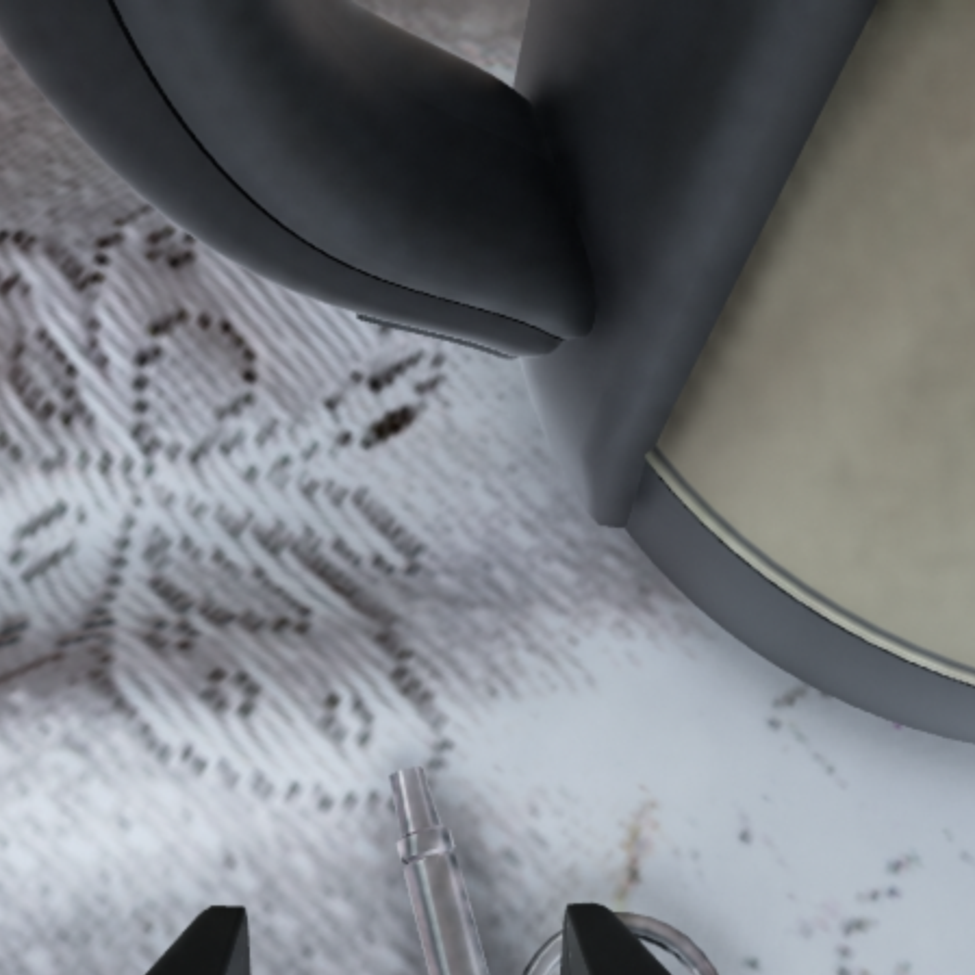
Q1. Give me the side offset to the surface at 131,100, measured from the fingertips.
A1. left 1.8 cm

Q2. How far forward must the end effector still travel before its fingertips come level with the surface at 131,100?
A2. 2.1 cm

